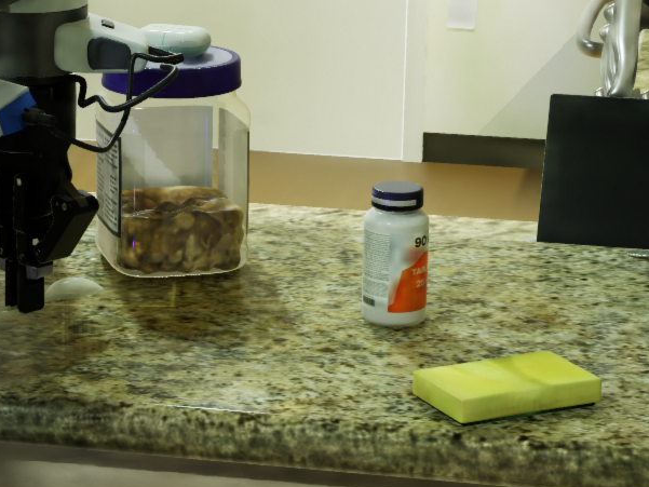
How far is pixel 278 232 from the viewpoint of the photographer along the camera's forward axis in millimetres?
2145

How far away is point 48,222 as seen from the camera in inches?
70.52

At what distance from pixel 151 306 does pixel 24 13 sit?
313 millimetres

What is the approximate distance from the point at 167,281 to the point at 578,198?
1.345 feet

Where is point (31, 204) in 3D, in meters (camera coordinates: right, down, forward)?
(-0.211, -0.028, 1.772)

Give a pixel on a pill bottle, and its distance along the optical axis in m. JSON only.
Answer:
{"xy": [392, 293], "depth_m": 1.882}

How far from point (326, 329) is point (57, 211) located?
25.0 centimetres

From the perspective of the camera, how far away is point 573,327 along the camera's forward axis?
6.247 ft

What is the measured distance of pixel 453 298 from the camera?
6.464ft

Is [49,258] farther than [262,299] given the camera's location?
No

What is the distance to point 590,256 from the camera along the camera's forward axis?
2.10 meters

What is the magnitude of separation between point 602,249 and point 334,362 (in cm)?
39.0

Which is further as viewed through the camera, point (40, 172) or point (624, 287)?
point (624, 287)

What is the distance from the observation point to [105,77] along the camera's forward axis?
1.99 meters

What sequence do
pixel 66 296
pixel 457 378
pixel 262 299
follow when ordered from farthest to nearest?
pixel 262 299 > pixel 66 296 > pixel 457 378

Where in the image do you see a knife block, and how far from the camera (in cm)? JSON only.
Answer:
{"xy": [637, 157], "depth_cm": 220.1}

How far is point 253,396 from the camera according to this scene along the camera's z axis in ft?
5.69

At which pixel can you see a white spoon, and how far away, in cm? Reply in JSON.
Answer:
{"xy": [82, 288], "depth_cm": 183.9}

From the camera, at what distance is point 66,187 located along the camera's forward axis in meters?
1.76

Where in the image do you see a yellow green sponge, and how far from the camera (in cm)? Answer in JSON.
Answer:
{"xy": [500, 397], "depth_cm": 169.0}

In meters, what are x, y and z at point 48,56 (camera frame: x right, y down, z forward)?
(-0.194, -0.131, 1.725)

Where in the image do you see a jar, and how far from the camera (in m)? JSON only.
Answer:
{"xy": [166, 217], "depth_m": 1.985}
